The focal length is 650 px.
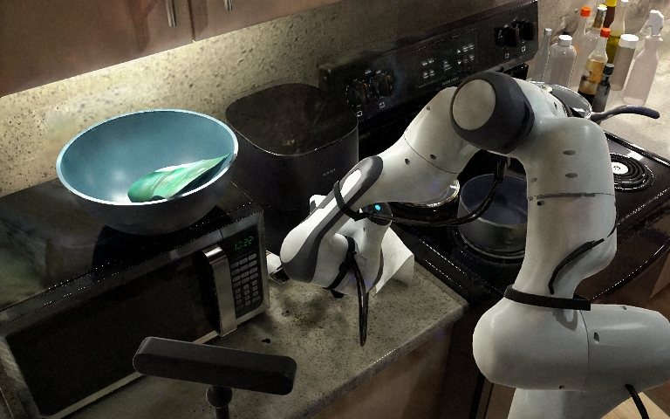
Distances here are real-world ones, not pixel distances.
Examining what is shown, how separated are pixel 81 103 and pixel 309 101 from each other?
478mm

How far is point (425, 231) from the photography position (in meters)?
1.485

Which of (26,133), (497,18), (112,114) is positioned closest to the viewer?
(26,133)

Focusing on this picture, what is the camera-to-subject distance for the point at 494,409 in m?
1.523

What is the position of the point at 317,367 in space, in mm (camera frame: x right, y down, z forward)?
(-33, 303, 1241)

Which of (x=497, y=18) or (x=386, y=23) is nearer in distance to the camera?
(x=386, y=23)

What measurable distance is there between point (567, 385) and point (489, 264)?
1.959 ft

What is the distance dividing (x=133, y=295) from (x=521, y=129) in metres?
0.667

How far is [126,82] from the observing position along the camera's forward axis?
1.291 meters

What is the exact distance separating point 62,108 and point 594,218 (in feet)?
3.176

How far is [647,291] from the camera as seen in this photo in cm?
187.1

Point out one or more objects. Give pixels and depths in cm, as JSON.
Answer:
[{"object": "spray bottle", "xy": [649, 55], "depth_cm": 196.2}, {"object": "large blue bowl", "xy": [163, 141], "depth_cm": 122.2}]

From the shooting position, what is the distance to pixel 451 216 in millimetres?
1522

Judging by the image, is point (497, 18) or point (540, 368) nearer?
point (540, 368)

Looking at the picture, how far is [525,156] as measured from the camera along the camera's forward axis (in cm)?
86.5

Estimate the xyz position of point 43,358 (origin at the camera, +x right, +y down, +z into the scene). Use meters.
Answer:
(-0.460, 0.235, 1.022)

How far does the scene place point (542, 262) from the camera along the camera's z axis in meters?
0.821

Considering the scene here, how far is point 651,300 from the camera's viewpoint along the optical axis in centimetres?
259.1
